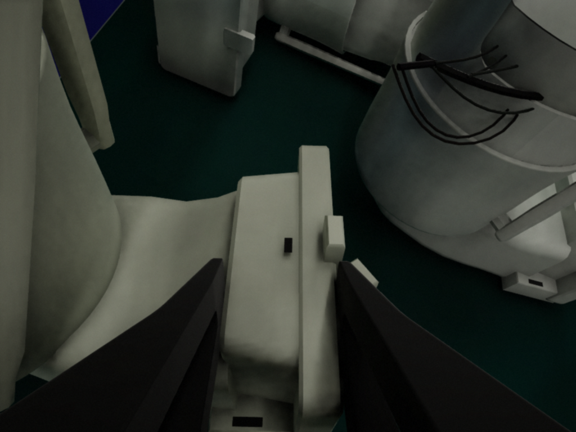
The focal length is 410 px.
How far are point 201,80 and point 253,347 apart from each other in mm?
223

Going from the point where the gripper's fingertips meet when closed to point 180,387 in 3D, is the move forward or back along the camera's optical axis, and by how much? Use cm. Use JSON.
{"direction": "back", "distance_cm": 2.1}

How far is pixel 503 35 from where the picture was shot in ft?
0.438

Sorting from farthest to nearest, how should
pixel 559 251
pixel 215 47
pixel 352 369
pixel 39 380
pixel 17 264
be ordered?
pixel 215 47
pixel 559 251
pixel 39 380
pixel 352 369
pixel 17 264

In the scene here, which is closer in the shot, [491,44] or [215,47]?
[491,44]

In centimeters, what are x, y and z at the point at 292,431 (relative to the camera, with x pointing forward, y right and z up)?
(13.4, 0.2, -7.1)

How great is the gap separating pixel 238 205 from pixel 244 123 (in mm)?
164

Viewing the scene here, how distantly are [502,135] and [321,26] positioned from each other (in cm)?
18.8

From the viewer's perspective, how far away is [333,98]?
1.045ft

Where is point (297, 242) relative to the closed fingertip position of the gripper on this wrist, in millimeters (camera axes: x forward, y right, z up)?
(9, 5, 9)

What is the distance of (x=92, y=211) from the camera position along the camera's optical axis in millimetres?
114

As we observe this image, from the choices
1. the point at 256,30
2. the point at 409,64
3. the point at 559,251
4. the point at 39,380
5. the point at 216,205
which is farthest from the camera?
the point at 256,30

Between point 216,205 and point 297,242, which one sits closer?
point 297,242

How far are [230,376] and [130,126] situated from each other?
19.6 centimetres

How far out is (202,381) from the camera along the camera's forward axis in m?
0.097

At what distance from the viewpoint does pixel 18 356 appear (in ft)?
0.284

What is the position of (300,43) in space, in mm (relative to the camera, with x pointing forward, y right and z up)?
(321, 9, 136)

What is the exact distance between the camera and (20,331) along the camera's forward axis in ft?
0.269

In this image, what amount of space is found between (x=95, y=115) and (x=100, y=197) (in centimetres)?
2.9

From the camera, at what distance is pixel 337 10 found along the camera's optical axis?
0.917 ft

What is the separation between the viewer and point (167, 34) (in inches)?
10.35

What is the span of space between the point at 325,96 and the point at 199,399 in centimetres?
26.5

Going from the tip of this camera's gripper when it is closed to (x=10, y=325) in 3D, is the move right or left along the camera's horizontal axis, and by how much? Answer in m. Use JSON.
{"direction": "left", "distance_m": 0.051}

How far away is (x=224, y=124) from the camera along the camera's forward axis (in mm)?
281

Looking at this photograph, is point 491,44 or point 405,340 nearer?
point 405,340

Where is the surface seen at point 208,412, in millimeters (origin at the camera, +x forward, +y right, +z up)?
(99, -19, -48)

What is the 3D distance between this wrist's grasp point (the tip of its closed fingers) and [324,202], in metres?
0.030
